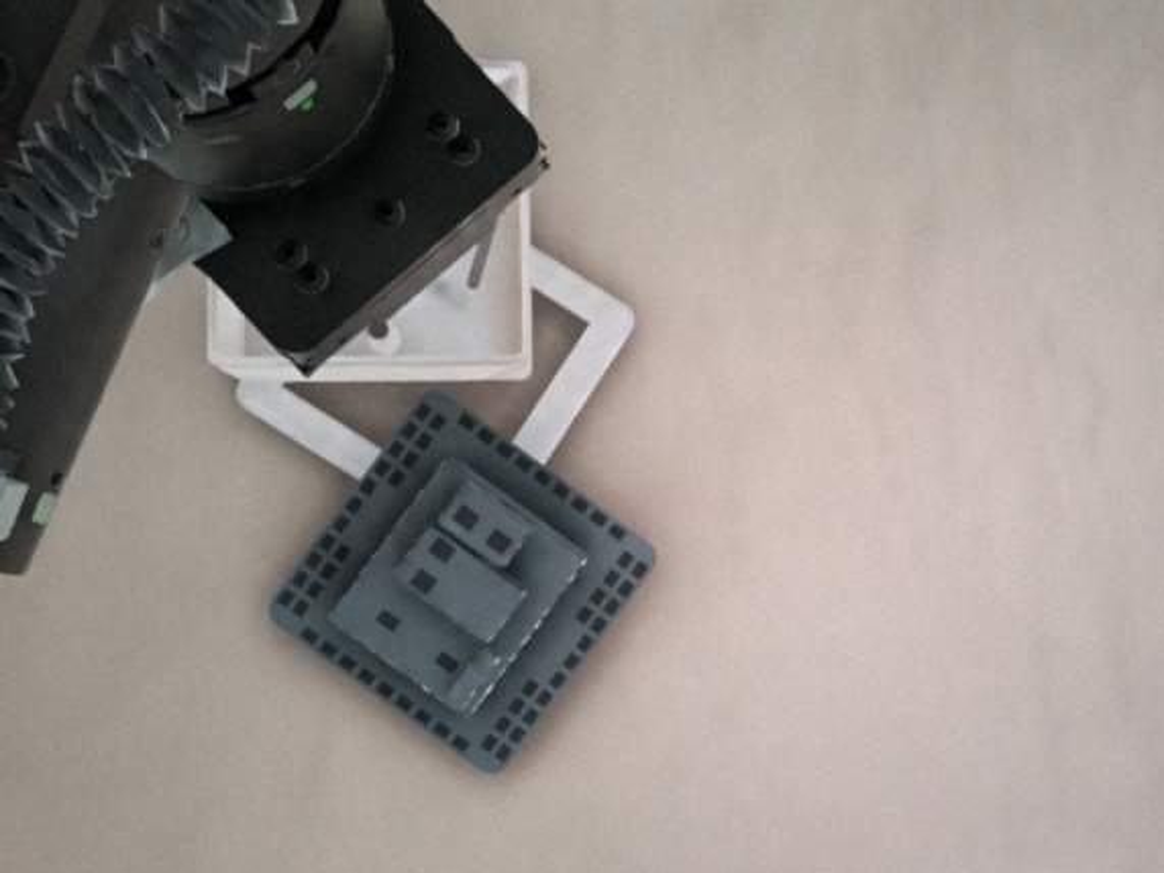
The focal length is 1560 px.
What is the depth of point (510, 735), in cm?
44.9
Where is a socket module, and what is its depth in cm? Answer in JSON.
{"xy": [484, 584], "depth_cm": 42.6}
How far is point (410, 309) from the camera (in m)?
0.456
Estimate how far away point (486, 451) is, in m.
0.444
